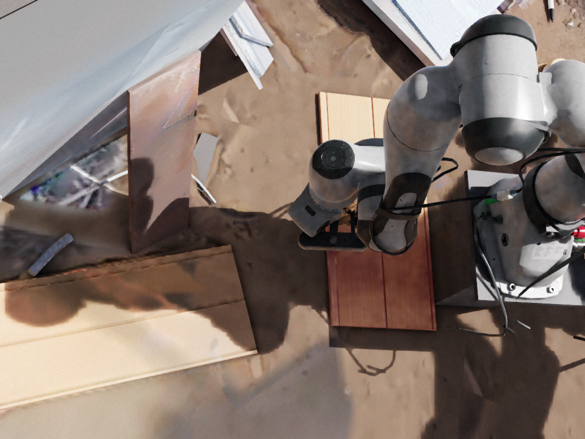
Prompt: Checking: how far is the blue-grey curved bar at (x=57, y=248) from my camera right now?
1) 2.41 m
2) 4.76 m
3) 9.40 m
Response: 1

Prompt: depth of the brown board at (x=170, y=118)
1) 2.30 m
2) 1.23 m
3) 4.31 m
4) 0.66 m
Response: 1

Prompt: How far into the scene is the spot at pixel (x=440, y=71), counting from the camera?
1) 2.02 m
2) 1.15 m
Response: 1

